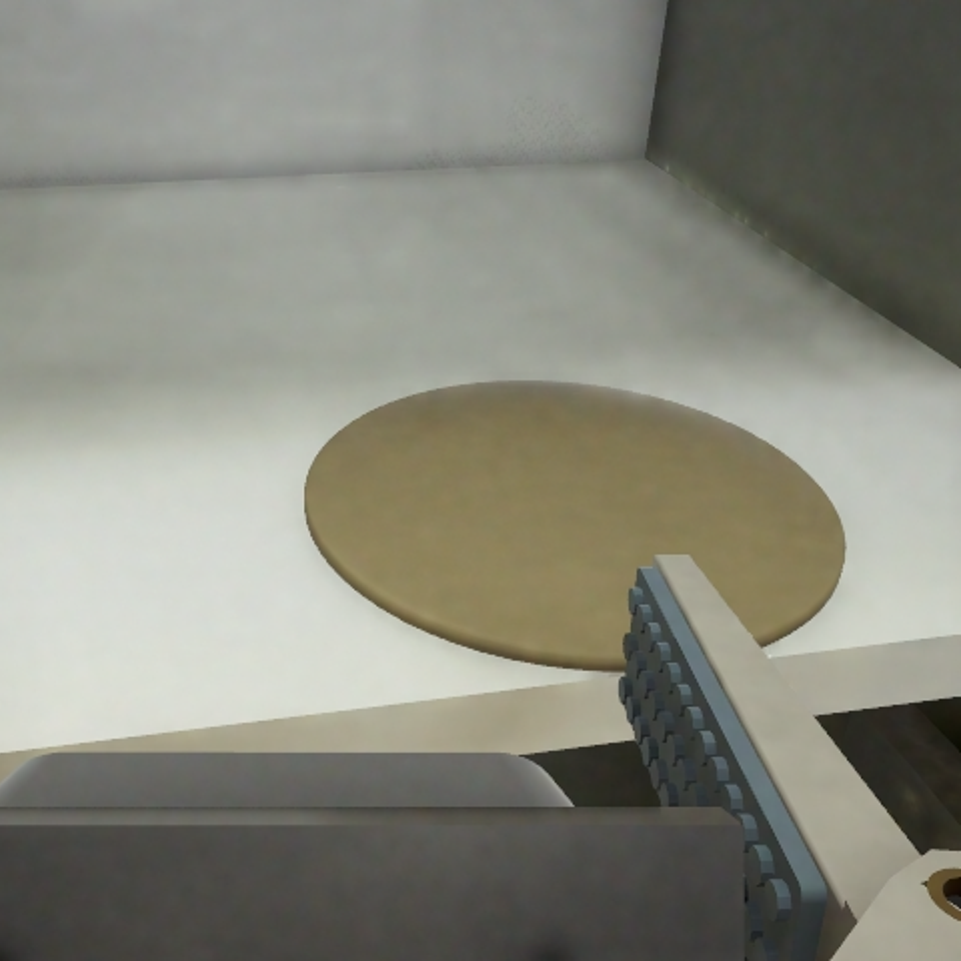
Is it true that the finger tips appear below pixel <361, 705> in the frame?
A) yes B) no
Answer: B
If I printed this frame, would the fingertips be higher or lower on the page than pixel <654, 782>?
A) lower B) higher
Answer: B
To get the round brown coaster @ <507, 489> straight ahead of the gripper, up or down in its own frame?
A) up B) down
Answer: B
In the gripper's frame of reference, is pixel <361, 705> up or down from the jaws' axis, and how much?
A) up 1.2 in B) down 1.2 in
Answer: B
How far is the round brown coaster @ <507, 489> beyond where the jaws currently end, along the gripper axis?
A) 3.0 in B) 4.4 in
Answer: A
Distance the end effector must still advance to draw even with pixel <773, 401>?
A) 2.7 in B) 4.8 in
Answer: B
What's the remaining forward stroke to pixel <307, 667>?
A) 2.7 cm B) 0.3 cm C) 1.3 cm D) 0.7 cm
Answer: A
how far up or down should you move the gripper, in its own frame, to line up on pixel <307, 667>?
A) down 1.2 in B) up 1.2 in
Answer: A
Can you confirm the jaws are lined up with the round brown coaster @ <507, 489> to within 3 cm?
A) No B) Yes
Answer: A
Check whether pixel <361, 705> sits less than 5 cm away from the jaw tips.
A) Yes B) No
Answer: A
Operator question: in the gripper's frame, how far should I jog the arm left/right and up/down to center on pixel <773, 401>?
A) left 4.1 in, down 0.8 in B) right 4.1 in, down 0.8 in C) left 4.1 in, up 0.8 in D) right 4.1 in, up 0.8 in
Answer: B
